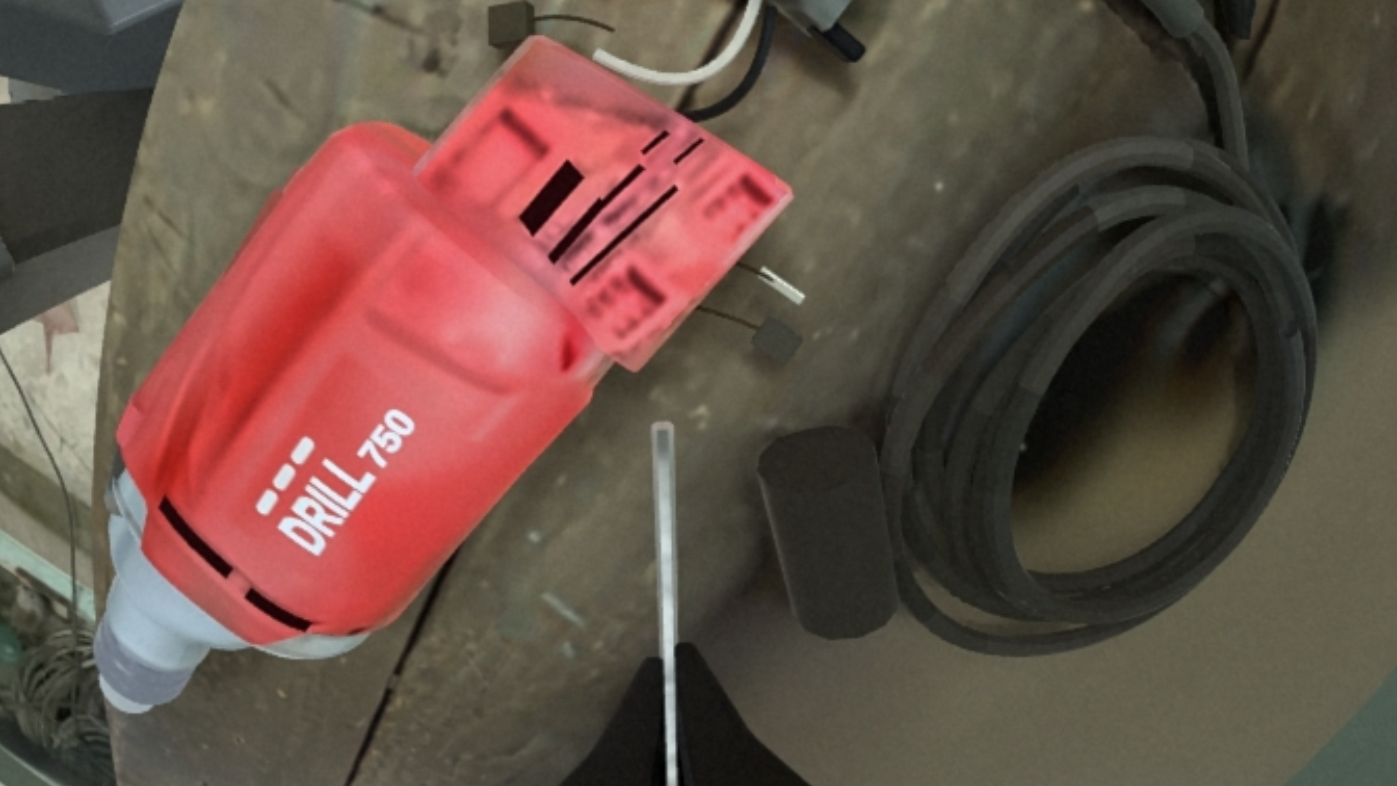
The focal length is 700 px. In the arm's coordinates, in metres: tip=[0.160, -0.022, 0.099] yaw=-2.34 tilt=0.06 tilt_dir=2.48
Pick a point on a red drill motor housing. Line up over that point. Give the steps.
Red drill motor housing: pixel (456, 275)
Going straight down, the gripper lands at: (661, 419)
Gap right in the picture ≈ -0.034 m
Gap up in the picture ≈ 0.060 m
Picture right, in the arm's axes = (cos(yaw), sin(yaw)) = (cos(-2.34), sin(-2.34)) = (-0.696, -0.718)
Picture up, in the arm's axes = (-sin(yaw), cos(yaw)) = (0.718, -0.696)
Move = gap right × picture right + gap up × picture up = -0.034 × (-0.696, -0.718) + 0.060 × (0.718, -0.696) = (0.067, -0.017) m
New position = tip + move = (0.160, -0.022) + (0.067, -0.017) = (0.227, -0.039) m
Distance to move = √(0.067² + (-0.017)²) = 0.069 m
Lined up already (within 0.02 m)? 0.069 ≥ 0.02, so no
